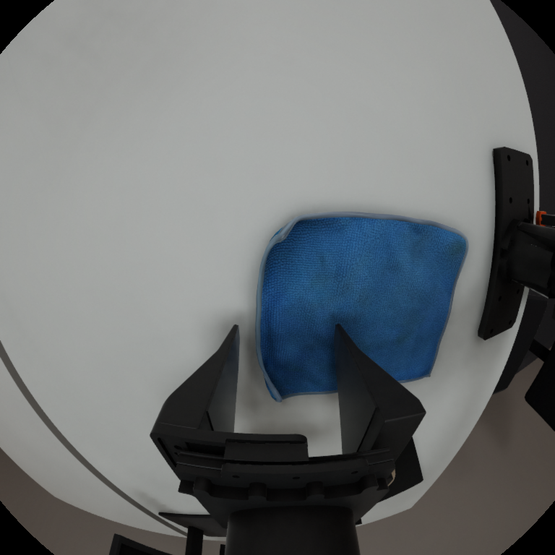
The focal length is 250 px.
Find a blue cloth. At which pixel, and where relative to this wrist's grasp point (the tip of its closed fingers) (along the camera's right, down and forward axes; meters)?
(410, 280), offset (0.095, -0.033, 0.017)

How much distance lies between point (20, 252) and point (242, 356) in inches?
9.31

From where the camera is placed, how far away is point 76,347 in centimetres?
17.5

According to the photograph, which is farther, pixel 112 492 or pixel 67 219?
pixel 112 492

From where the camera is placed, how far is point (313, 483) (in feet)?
0.21

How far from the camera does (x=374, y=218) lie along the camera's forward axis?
14.8 cm

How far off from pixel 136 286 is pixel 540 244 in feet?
1.09

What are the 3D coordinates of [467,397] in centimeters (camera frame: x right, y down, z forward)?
(27.0, 17.1, 24.6)

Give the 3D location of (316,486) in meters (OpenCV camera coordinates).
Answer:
(0.013, 0.071, 0.061)

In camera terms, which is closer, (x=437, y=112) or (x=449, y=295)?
(x=437, y=112)

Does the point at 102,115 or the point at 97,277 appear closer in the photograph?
the point at 102,115

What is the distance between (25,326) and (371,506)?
336mm

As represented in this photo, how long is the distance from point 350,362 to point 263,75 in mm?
181

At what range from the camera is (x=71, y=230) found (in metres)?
0.14

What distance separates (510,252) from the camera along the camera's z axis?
0.15 m

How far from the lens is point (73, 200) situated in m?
0.13

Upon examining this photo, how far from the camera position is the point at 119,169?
0.435ft

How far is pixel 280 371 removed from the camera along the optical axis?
0.623 ft
